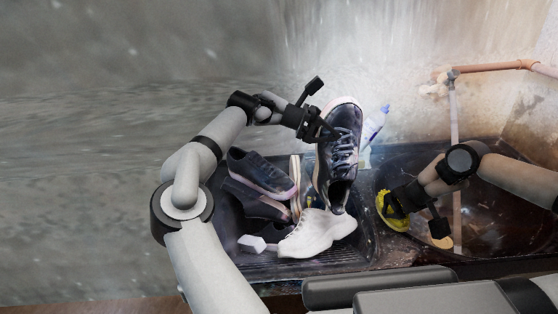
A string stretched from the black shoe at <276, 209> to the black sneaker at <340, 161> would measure 32.3 cm.
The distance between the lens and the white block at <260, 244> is 91.2 cm.
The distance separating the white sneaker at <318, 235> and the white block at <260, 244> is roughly 20.1 cm.
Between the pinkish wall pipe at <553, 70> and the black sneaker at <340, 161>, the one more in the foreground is the black sneaker.
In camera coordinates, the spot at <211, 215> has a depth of 41.7 cm.
